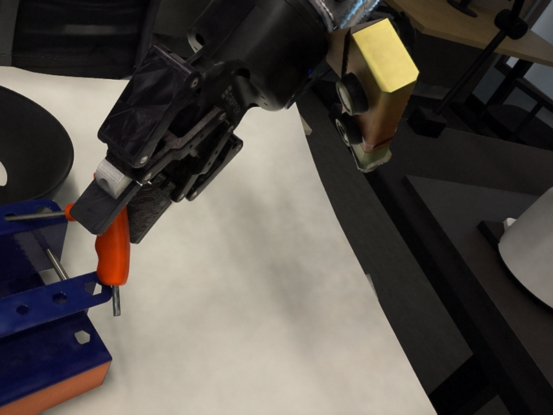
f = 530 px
Operator: How far is the surface at x=316, y=225 located from the orange handled wrench seen at x=118, y=259?
[A] 307 mm
[B] 152 mm
[C] 216 mm
[D] 107 mm
Robot: A
Operator: how far away is the orange handled wrench seen at x=118, y=259 from the camera in this shot
[A] 321 mm
[B] 469 mm
Robot: A
Operator: Which one is closer up, the surface at x=349, y=48 or the surface at x=32, y=404?
[A] the surface at x=32, y=404
[B] the surface at x=349, y=48
Robot: B
